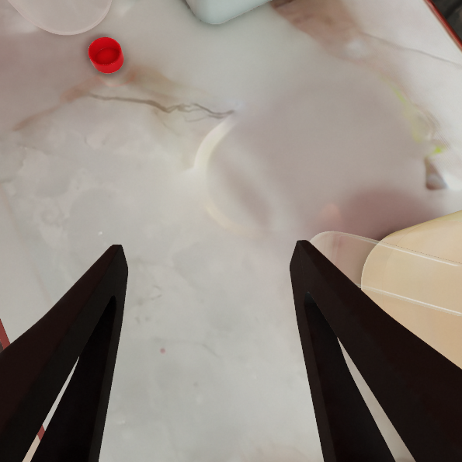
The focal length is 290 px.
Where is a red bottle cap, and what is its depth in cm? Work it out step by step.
Position in the image: (109, 52)
Edges: (100, 38), (111, 72)
Apparent size = √((111 − 100)² + (72 − 38)²) = 36 px
Real size ≈ 3.3 cm
Distance from the camera = focal length × real size / apparent size = 290 × 3.3 / 36 = 26.6 cm
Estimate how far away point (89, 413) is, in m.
0.074
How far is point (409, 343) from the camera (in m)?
0.051
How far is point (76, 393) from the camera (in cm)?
7.6
